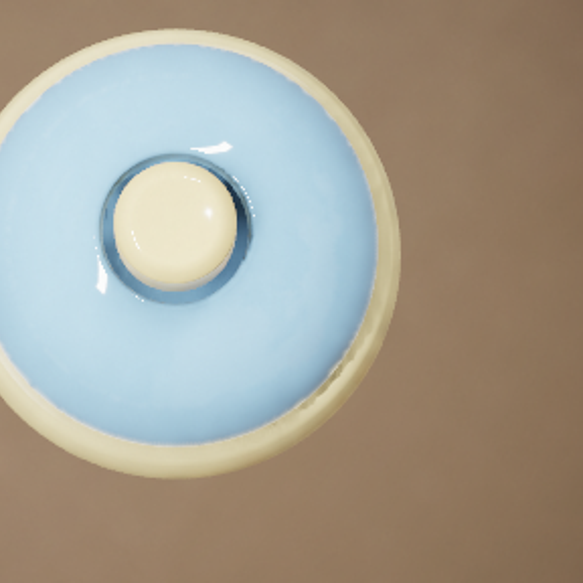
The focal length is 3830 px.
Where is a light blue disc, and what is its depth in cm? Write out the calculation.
Position in the image: (201, 339)
Opposite edges: (176, 28), (176, 479)
Apparent size = 479 - 28 = 451 px
True size ≈ 6.7 cm
Depth = focal length · true size / apparent size = 3830 · 6.7 / 451 = 56.9 cm
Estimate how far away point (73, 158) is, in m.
0.552
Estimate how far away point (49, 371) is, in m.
0.557
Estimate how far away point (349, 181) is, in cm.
55.8
